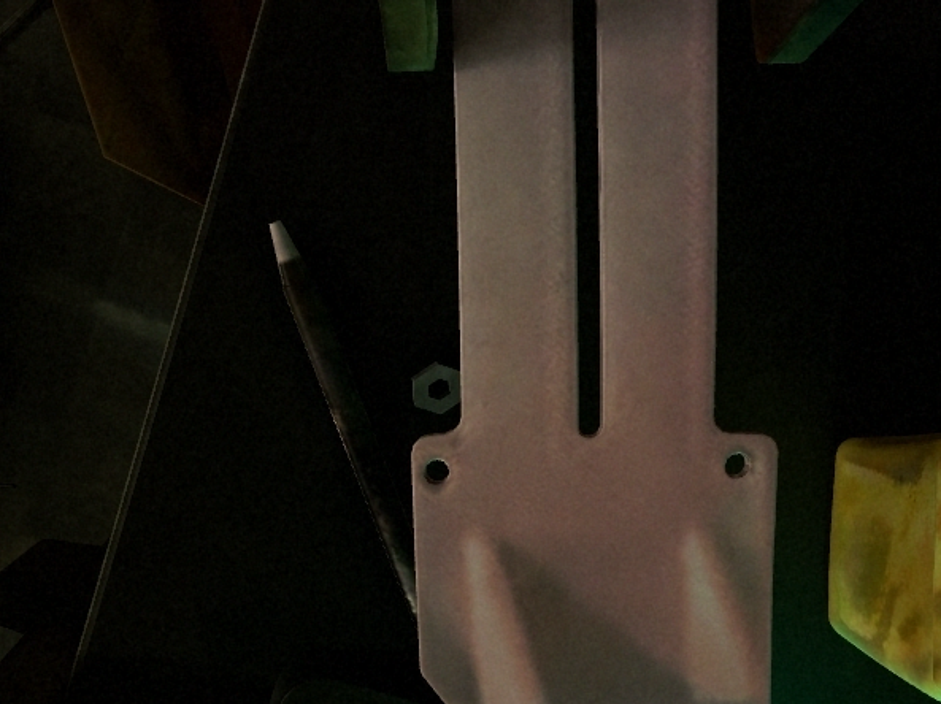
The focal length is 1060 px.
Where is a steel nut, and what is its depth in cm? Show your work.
Pixel: (434, 401)
Endpoints: (437, 361), (437, 413)
Apparent span = 413 - 361 = 52 px
Physical span ≈ 1.1 cm
Depth = focal length * physical span / apparent span = 1060 * 1.1 / 52 = 22.4 cm
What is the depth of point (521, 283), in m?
0.164
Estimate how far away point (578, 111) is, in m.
0.221
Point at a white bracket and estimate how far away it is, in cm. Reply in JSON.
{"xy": [606, 549], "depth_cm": 17.0}
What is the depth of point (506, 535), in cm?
16.9
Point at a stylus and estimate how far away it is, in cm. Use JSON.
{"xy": [391, 527], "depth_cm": 22.6}
